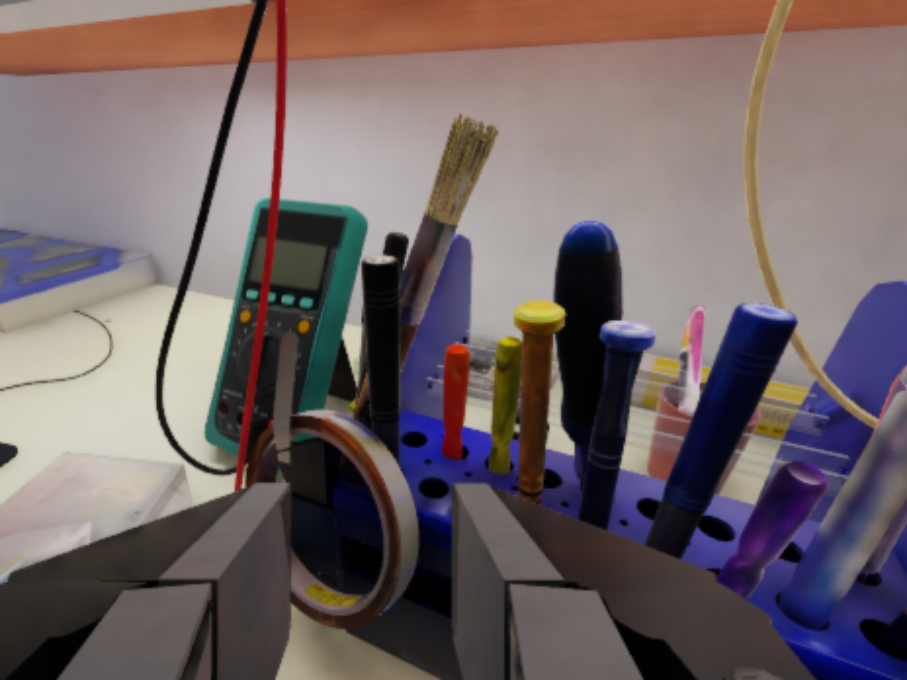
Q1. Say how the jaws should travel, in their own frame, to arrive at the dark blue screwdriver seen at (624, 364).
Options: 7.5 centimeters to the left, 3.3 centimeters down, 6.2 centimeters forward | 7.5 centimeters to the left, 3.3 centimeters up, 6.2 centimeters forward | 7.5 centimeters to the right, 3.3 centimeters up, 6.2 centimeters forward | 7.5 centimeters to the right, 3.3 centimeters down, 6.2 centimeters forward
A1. 7.5 centimeters to the right, 3.3 centimeters up, 6.2 centimeters forward

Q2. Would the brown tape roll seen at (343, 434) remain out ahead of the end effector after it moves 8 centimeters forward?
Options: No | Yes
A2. Yes

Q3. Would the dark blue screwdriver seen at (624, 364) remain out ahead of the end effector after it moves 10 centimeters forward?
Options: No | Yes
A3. No

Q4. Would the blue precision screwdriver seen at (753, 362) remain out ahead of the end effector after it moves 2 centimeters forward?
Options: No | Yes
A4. Yes

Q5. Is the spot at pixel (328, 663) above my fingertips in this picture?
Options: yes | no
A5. no

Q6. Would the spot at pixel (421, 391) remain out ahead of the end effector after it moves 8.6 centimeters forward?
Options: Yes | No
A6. Yes

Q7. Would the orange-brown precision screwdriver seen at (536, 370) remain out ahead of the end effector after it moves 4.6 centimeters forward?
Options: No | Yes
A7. Yes

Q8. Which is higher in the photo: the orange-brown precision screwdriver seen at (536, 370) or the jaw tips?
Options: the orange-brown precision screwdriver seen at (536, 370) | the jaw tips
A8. the orange-brown precision screwdriver seen at (536, 370)

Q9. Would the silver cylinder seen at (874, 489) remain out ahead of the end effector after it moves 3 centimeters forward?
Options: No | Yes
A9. Yes

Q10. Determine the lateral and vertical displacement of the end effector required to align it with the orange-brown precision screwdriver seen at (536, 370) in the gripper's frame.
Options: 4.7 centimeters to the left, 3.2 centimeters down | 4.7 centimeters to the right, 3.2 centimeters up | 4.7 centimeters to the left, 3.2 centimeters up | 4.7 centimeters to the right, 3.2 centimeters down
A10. 4.7 centimeters to the right, 3.2 centimeters up

